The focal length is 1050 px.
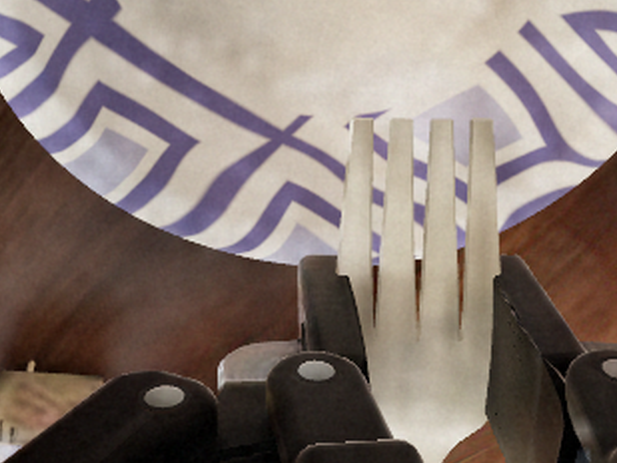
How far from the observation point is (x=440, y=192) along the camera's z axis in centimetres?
15.9

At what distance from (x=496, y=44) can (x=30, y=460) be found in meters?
0.17

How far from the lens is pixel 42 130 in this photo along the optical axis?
211 millimetres

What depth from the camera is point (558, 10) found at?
233 mm

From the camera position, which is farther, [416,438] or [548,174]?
[548,174]

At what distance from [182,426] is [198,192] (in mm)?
118

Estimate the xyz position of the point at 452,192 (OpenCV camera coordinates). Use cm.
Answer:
(2.1, -0.6, 15.9)

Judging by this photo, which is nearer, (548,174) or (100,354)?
(548,174)

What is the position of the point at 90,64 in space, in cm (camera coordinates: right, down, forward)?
(-4.6, -3.5, 22.0)

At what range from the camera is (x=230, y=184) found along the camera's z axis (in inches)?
9.16

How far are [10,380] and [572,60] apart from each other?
0.17 m

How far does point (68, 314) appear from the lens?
29.0cm

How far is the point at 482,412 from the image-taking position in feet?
0.54

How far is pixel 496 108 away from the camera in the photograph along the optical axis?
239mm

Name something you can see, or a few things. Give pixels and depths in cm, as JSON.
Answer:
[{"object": "beige fork", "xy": [436, 392], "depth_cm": 16.2}]

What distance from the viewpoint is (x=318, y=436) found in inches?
4.36

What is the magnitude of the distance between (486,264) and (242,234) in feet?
0.27
